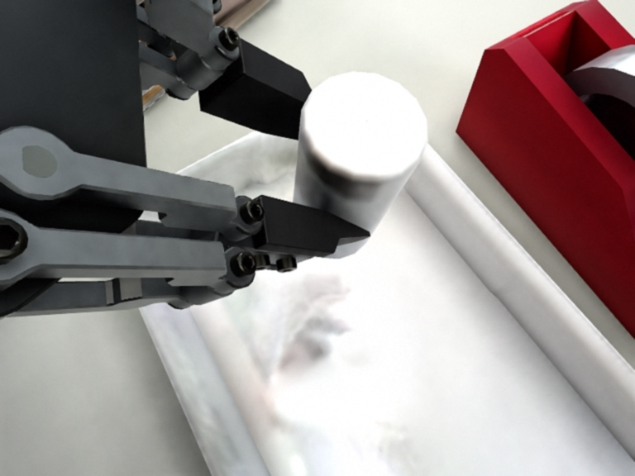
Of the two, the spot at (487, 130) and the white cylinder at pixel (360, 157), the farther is the spot at (487, 130).
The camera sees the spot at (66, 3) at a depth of 78 mm.
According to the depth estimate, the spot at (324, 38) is 348 mm from the camera.
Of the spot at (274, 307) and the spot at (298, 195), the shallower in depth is the spot at (298, 195).
